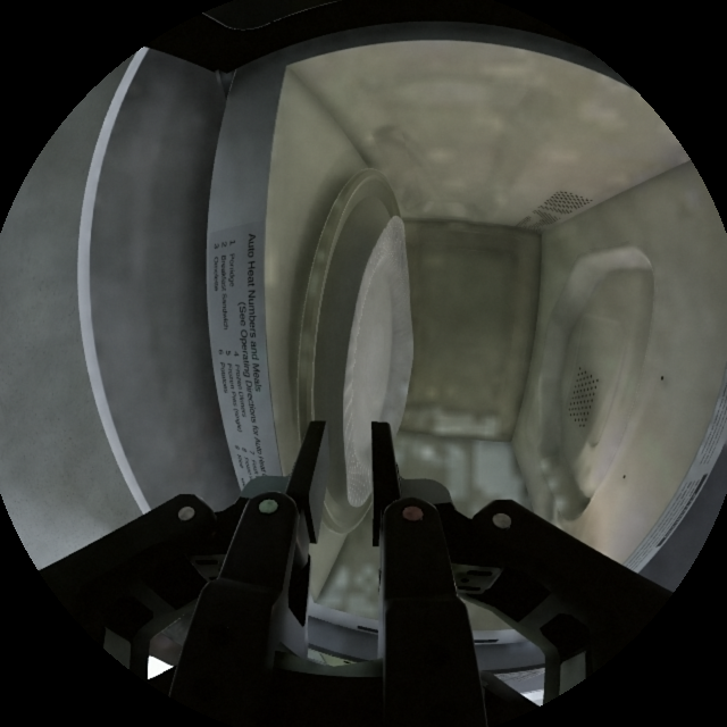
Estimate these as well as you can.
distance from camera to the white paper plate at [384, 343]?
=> ~24.3 centimetres
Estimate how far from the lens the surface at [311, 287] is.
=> ~8.9 centimetres
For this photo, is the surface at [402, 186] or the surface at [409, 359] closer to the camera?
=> the surface at [402, 186]
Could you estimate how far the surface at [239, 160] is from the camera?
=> ~6.9 centimetres
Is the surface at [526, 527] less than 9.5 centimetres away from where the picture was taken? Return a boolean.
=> true
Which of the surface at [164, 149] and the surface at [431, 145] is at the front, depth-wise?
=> the surface at [164, 149]
